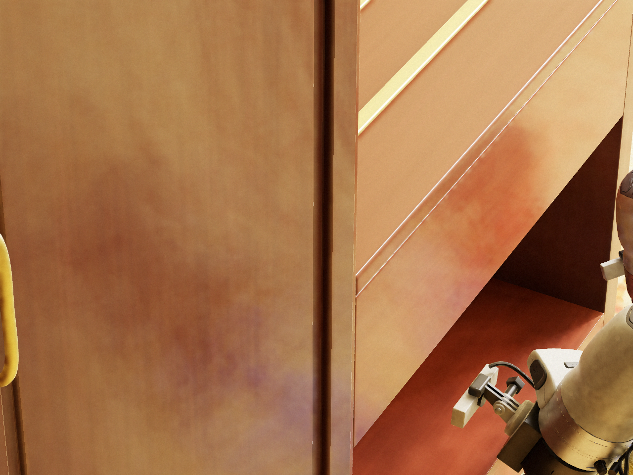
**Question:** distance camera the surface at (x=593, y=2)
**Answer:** 9 ft.

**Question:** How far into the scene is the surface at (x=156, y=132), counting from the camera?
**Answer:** 6 ft.

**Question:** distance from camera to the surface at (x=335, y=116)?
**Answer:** 7 ft.

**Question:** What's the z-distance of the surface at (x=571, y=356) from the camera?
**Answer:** 8 ft.

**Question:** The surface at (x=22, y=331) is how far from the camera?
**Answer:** 6 ft.

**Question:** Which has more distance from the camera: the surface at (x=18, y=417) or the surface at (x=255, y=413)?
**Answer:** The surface at (x=255, y=413).

